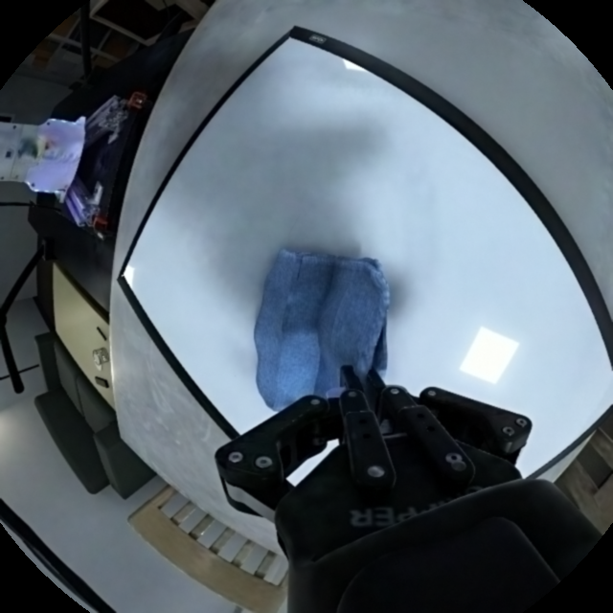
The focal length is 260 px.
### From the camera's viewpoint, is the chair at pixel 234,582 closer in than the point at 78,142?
no

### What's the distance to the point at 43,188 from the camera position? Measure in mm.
275 mm

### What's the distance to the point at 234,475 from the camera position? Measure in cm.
7 cm

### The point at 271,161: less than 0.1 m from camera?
no

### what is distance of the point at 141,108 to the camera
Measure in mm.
309 mm

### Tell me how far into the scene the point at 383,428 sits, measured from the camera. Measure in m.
0.11 m

